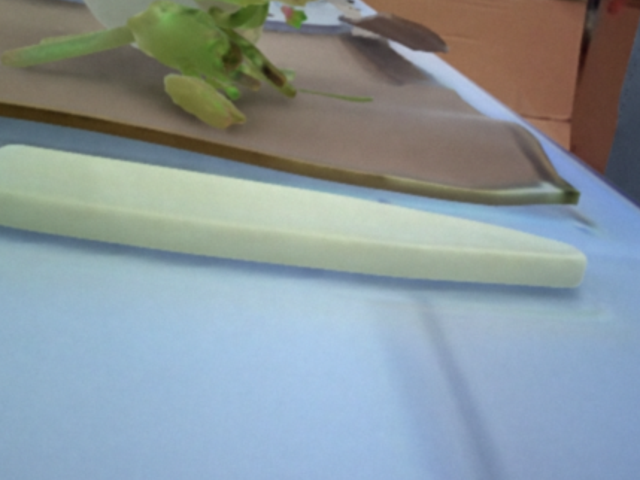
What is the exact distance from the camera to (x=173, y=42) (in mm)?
210

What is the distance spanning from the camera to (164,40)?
209 mm

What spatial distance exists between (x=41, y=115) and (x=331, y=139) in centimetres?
6.9

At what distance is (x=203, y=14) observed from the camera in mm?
217

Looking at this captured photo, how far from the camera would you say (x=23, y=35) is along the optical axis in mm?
294

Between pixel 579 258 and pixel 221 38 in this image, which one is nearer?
pixel 579 258

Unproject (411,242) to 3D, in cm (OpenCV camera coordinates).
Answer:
(1.5, 0.0, 13.7)

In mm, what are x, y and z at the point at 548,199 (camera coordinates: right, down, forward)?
(51, -9, 188)

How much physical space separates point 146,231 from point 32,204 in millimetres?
18

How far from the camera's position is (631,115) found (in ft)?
2.240

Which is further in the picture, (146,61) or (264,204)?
(146,61)

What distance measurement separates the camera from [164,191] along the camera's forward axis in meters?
0.142

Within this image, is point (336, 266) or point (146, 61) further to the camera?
point (146, 61)

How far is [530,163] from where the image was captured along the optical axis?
0.670 feet

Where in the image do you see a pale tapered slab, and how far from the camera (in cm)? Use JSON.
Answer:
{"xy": [175, 199], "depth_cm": 14.0}

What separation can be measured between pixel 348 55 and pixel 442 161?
0.188 metres

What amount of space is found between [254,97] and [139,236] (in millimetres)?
122

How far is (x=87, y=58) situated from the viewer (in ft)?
0.880
